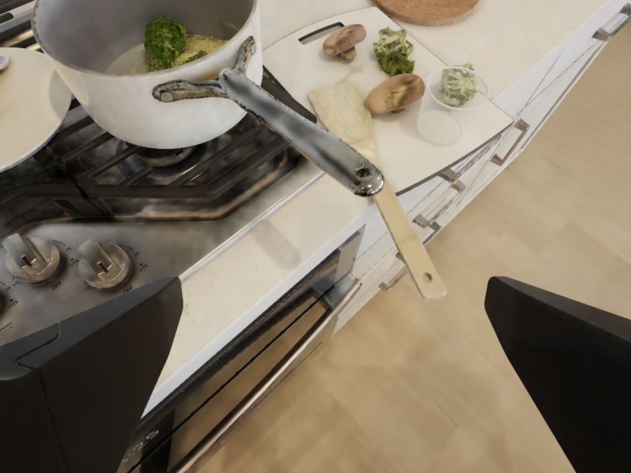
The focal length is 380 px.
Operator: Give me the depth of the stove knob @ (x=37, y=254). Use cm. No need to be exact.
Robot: 35 centimeters
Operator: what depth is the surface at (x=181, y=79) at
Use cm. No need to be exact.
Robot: 31 centimeters
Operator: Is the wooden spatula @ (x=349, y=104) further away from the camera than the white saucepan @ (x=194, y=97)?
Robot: yep
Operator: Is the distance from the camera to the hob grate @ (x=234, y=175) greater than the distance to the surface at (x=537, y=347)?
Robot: yep
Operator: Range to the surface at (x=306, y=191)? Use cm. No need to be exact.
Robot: 44 centimeters
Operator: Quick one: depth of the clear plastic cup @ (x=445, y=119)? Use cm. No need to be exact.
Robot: 43 centimeters
